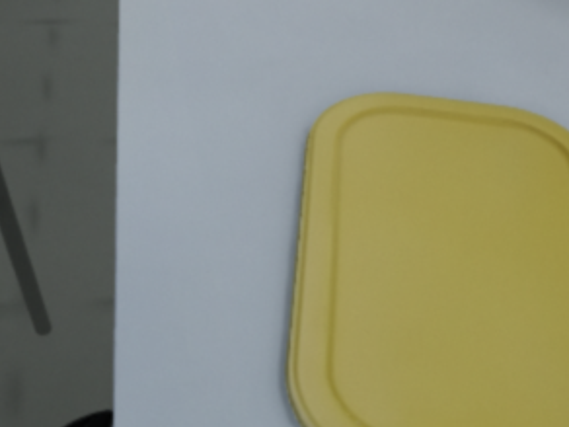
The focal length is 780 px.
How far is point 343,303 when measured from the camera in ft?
1.144

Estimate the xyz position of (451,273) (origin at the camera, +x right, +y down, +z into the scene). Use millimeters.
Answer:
(79, 28, 364)

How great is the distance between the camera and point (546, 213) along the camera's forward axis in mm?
396

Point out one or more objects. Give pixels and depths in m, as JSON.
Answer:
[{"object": "yellow box lid", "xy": [486, 385], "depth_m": 0.319}]

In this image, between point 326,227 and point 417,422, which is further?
point 326,227

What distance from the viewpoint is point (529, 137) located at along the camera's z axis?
441 millimetres

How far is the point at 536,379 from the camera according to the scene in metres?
0.321

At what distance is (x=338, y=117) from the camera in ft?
1.445

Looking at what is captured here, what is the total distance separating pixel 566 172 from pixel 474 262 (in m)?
0.094

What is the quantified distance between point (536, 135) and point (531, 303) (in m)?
0.129

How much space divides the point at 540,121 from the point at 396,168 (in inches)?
3.94

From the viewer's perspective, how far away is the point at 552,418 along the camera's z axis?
307mm

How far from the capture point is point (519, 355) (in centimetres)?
33.0

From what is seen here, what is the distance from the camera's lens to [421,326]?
340 mm

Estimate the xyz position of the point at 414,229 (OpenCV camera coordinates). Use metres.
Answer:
(0.064, 0.007, 0.384)
